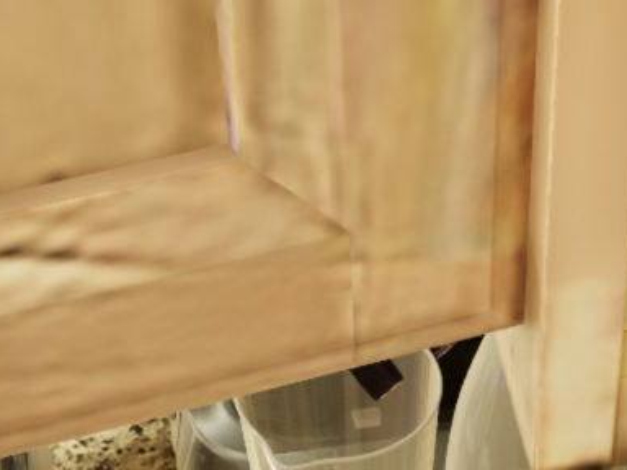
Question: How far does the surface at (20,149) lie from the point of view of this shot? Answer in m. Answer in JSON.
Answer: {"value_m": 0.276}

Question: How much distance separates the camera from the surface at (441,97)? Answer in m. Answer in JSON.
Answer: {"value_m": 0.285}

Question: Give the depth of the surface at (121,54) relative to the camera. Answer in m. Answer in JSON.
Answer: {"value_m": 0.271}

